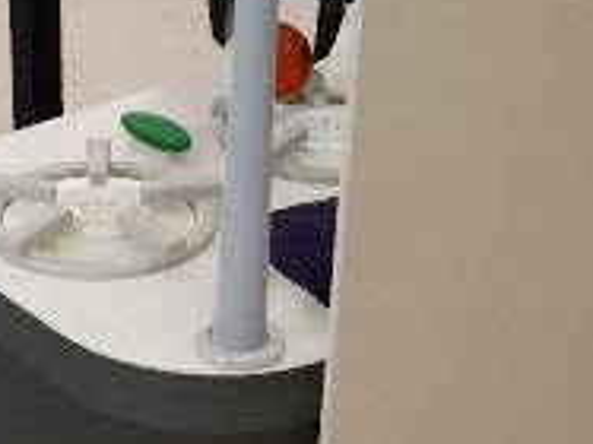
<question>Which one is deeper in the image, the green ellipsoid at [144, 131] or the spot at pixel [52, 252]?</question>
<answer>the green ellipsoid at [144, 131]</answer>
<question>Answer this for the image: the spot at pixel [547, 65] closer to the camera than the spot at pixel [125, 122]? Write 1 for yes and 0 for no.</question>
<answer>1</answer>
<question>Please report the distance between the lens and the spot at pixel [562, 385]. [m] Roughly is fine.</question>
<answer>0.82 m</answer>
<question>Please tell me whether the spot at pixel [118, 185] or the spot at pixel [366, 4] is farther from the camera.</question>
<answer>the spot at pixel [118, 185]</answer>
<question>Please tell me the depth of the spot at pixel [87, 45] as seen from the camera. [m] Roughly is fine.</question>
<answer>2.66 m</answer>
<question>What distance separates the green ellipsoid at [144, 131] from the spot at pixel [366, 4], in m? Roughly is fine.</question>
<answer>0.29 m</answer>
